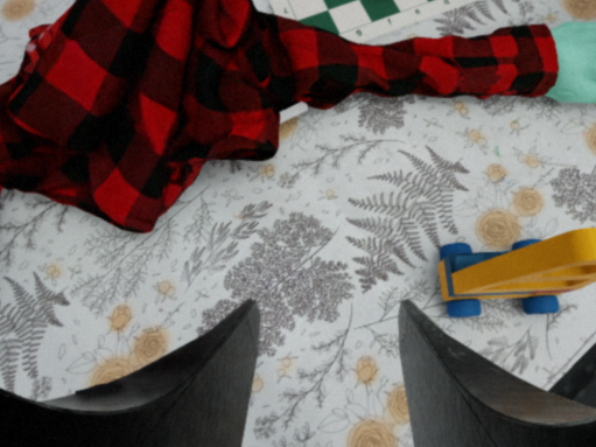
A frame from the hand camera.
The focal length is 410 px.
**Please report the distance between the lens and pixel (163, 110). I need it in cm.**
Around 34.8 centimeters.

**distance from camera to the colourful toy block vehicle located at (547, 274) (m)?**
0.241 meters or so.

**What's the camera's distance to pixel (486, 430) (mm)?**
Pixel (486, 430) sits about 62 millimeters away.

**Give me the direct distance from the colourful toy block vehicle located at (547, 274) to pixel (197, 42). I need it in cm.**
I'd say 30.5 centimeters.

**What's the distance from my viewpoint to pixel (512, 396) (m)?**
0.068 meters from the camera.

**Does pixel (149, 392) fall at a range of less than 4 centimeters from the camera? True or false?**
false

